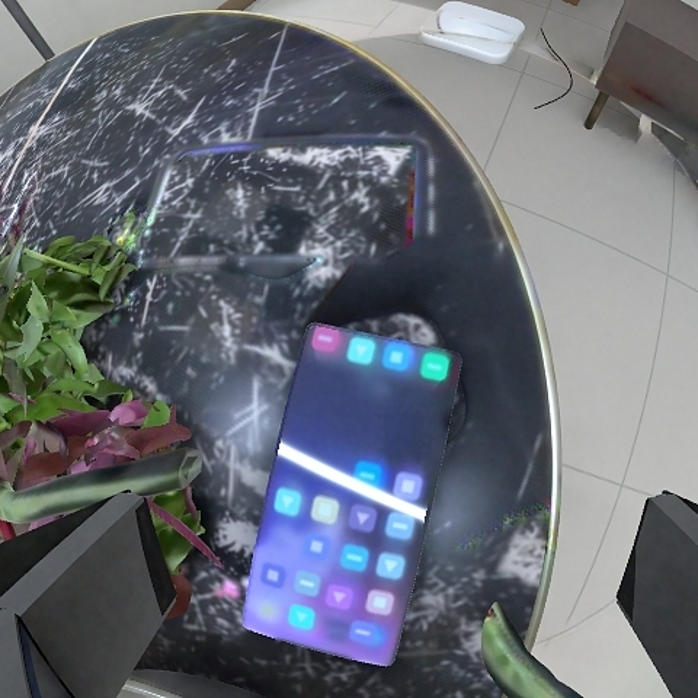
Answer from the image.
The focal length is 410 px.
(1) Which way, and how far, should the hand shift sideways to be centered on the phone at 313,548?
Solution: The sideways correction needed to align the end effector with the phone at 313,548 is 0.034m left.
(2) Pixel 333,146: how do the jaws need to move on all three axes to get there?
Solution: Relative to the gripper's fingertips, pixel 333,146 is positioned 0.036m left, 0.125m up and 0.147m forward.
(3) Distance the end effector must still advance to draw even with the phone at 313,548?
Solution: The approach depth from the fingertips to the phone at 313,548 is about 0.056m.
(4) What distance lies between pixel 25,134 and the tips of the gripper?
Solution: The Euclidean distance from the gripper fingertips to pixel 25,134 is 0.437m.
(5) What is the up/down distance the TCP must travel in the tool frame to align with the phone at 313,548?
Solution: The gripper-frame vertical offset from the gripper line to the phone at 313,548 comes out to 0.052m down.
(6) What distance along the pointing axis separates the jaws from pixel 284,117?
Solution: Along where the gripper points, the separation between its tips and pixel 284,117 is 0.158m.
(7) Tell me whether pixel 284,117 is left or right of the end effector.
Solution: To reach pixel 284,117, the hand has to go left.
